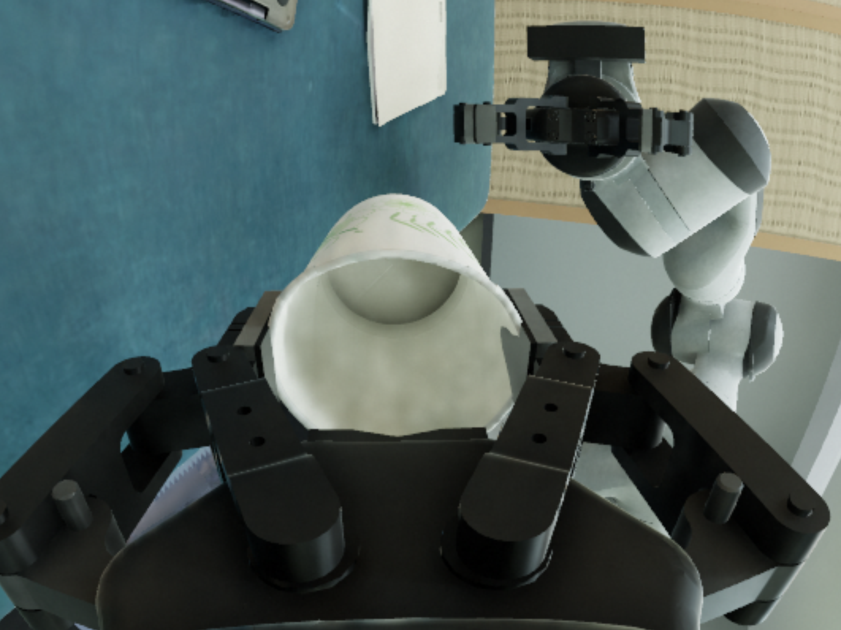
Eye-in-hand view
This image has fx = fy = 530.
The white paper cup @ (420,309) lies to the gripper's right.
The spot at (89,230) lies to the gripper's left.
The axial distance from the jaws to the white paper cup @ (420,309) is 5 centimetres.
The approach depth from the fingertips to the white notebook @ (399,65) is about 43 centimetres.
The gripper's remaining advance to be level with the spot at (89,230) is 9 centimetres.
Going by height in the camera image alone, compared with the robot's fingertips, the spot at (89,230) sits higher.
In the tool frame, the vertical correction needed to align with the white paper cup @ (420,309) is 2 centimetres down.
